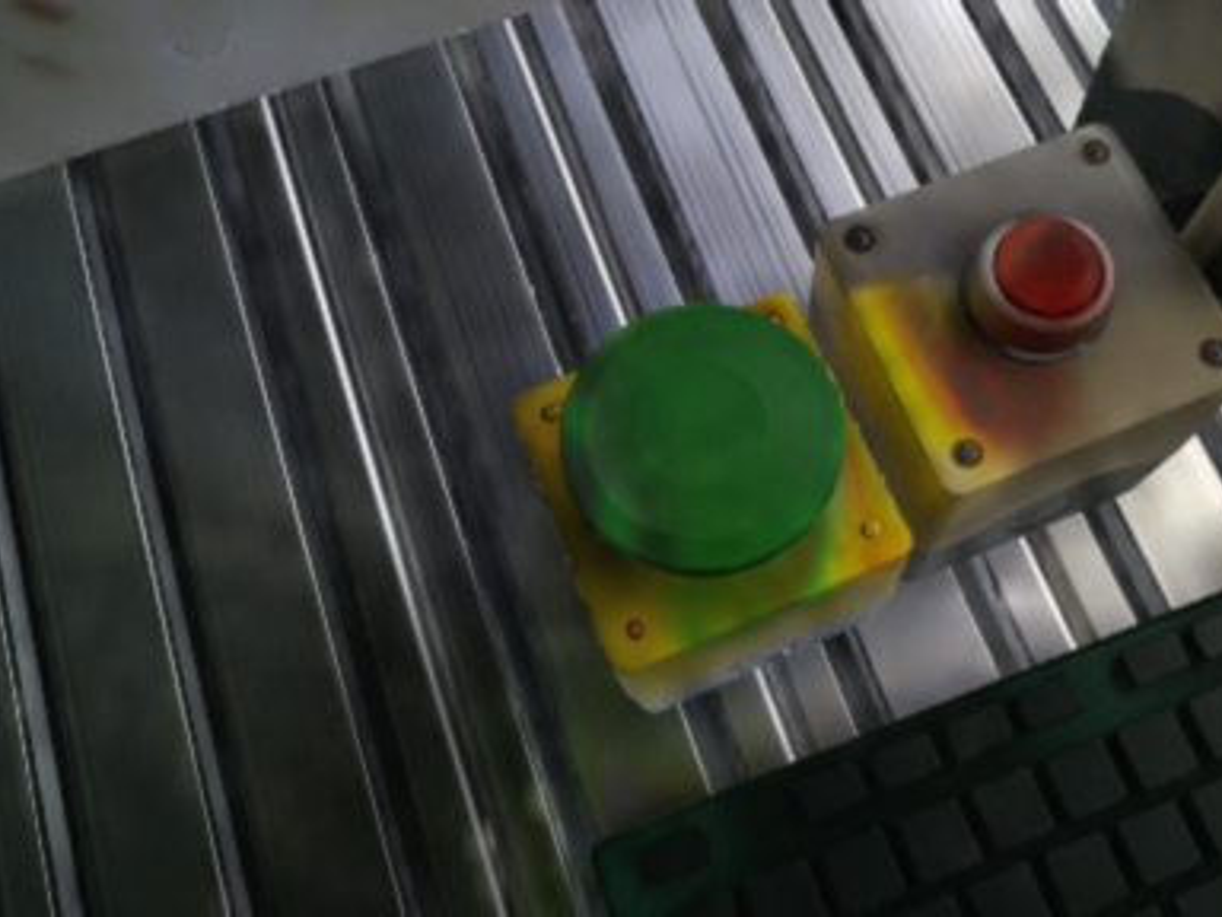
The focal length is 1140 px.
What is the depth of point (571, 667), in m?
0.30
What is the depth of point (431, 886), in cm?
29.1
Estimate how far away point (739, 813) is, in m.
0.27
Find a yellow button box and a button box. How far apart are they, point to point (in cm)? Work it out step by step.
Yellow button box: at (752, 491), depth ≈ 21.0 cm
Button box: at (1023, 342), depth ≈ 23.1 cm
Offset across the image ≈ 6.2 cm
Depth offset = 23.1 - 21.0 = 2.1 cm
Straight-line distance = sqrt(offset across the image^2 + depth offset^2) = sqrt(6.2^2 + 2.1^2) = 6.5 cm
